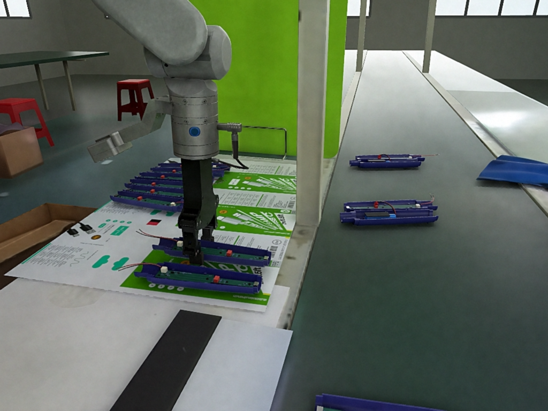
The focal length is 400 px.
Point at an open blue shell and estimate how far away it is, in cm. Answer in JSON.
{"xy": [401, 219], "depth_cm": 68.7}
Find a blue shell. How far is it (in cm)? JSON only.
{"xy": [170, 183], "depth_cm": 83.1}
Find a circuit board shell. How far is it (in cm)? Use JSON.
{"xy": [251, 259], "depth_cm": 55.2}
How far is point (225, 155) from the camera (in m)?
1.055
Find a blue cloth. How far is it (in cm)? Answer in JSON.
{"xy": [512, 170], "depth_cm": 89.7}
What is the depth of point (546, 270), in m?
0.575
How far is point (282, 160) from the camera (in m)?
1.021
